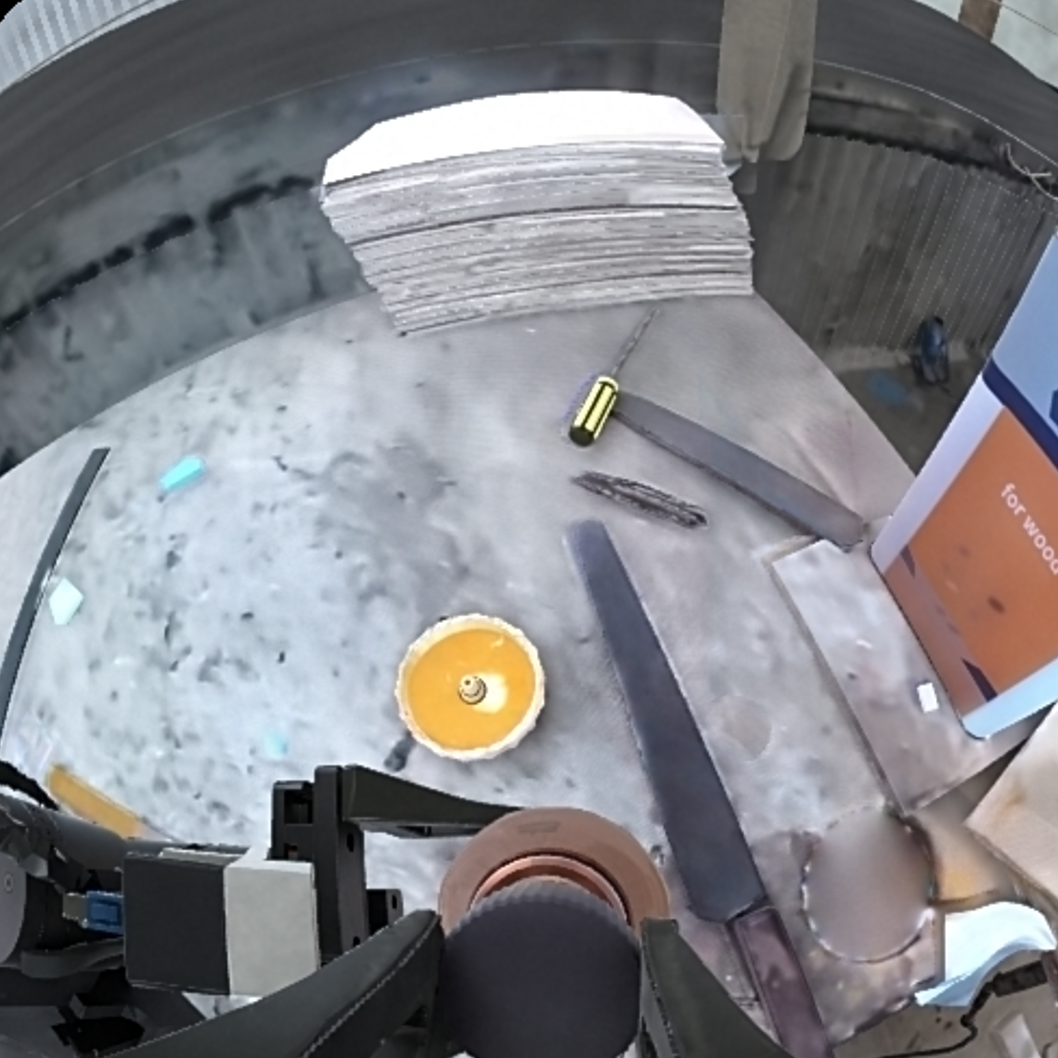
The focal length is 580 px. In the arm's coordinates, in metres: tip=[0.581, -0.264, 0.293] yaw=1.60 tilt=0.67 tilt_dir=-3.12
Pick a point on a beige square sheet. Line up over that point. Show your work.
Beige square sheet: at (1052, 803)
Going straight down, the gripper lands at: (588, 898)
Gap right in the picture ≈ 0.339 m
Gap up in the picture ≈ 0.027 m
Picture right, in the arm's axes = (cos(yaw), sin(yaw)) = (cos(1.60), sin(1.60)) = (-0.029, 1.000)
Picture up, in the arm's axes = (-sin(yaw), cos(yaw)) = (-1.000, -0.029)
Move = gap right × picture right + gap up × picture up = 0.339 × (-0.029, 1.000) + 0.027 × (-1.000, -0.029) = (-0.037, 0.338) m
New position = tip + move = (0.581, -0.264) + (-0.037, 0.338) = (0.544, 0.074) m
Distance to move = √((-0.037)² + 0.338²) = 0.340 m
Lined up already (within 0.02 m)? 0.340 ≥ 0.02, so no
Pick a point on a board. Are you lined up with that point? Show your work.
Board: at (892, 729)
Going straight down, the gripper lands at: (588, 898)
Gap right in the picture ≈ 0.212 m
Gap up in the picture ≈ 0.101 m
Picture right, in the arm's axes = (cos(yaw), sin(yaw)) = (cos(1.60), sin(1.60)) = (-0.029, 1.000)
Picture up, in the arm's axes = (-sin(yaw), cos(yaw)) = (-1.000, -0.029)
Move = gap right × picture right + gap up × picture up = 0.212 × (-0.029, 1.000) + 0.101 × (-1.000, -0.029) = (-0.107, 0.209) m
New position = tip + move = (0.581, -0.264) + (-0.107, 0.209) = (0.474, -0.055) m
Distance to move = √((-0.107)² + 0.209²) = 0.235 m
Lined up (within 0.02 m)? 0.235 ≥ 0.02, so no
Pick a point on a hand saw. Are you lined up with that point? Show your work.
Hand saw: at (653, 688)
Going straight down, the gripper lands at: (588, 898)
Gap right in the picture ≈ 0.043 m
Gap up in the picture ≈ 0.140 m
Picture right, in the arm's axes = (cos(yaw), sin(yaw)) = (cos(1.60), sin(1.60)) = (-0.029, 1.000)
Picture up, in the arm's axes = (-sin(yaw), cos(yaw)) = (-1.000, -0.029)
Move = gap right × picture right + gap up × picture up = 0.043 × (-0.029, 1.000) + 0.140 × (-1.000, -0.029) = (-0.141, 0.039) m
New position = tip + move = (0.581, -0.264) + (-0.141, 0.039) = (0.440, -0.225) m
Distance to move = √((-0.141)² + 0.039²) = 0.146 m
Lined up (within 0.02 m)? 0.146 ≥ 0.02, so no
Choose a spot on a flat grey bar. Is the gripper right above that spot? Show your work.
Flat grey bar: at (781, 484)
Going straight down, the gripper lands at: (588, 898)
Gap right in the picture ≈ 0.156 m
Gap up in the picture ≈ 0.311 m
Picture right, in the arm's axes = (cos(yaw), sin(yaw)) = (cos(1.60), sin(1.60)) = (-0.029, 1.000)
Picture up, in the arm's axes = (-sin(yaw), cos(yaw)) = (-1.000, -0.029)
Move = gap right × picture right + gap up × picture up = 0.156 × (-0.029, 1.000) + 0.311 × (-1.000, -0.029) = (-0.316, 0.147) m
New position = tip + move = (0.581, -0.264) + (-0.316, 0.147) = (0.265, -0.117) m
Distance to move = √((-0.316)² + 0.147²) = 0.349 m
Lined up (within 0.02 m)? 0.349 ≥ 0.02, so no
